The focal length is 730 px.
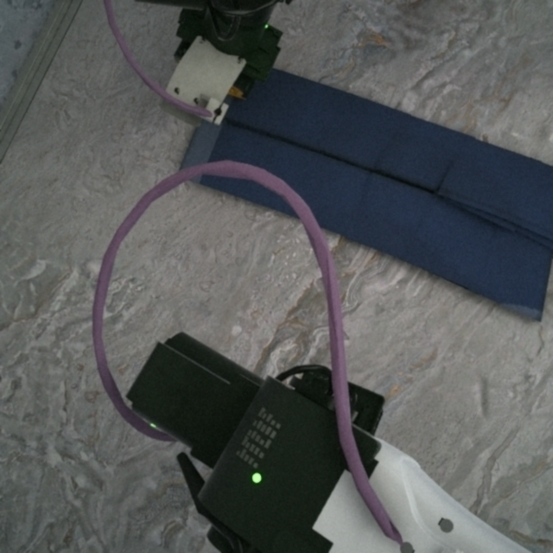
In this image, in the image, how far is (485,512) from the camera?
69.1 cm

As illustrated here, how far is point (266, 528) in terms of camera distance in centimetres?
31.4

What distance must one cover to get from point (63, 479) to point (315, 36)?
54.8 centimetres

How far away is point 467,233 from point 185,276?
0.294 meters

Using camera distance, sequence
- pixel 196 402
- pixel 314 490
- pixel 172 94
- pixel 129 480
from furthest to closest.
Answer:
pixel 129 480 → pixel 172 94 → pixel 196 402 → pixel 314 490

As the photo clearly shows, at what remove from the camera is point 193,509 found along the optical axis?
2.384 ft

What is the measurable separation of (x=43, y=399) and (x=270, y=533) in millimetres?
518

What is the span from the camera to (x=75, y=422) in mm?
760

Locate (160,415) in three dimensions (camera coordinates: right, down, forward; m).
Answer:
(-0.063, 0.075, 0.393)

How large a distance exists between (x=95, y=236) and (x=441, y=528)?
1.939ft

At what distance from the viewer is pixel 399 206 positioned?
744 mm

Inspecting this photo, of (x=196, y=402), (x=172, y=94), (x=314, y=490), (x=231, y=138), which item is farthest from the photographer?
(x=231, y=138)

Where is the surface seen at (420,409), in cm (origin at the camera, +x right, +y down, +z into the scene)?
(14.2, 13.1, 71.7)

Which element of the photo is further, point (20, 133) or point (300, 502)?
point (20, 133)

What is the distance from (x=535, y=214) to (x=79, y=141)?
0.498 meters

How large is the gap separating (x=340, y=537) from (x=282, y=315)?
0.457 m

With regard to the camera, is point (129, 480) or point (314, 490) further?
point (129, 480)

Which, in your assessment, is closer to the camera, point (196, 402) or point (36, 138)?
point (196, 402)

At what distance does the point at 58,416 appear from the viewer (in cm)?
76.4

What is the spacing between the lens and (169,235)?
0.787m

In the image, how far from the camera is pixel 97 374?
0.767 m

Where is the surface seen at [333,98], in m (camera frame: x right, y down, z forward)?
(0.061, -0.192, 0.785)

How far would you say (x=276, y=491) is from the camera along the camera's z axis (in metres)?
0.318
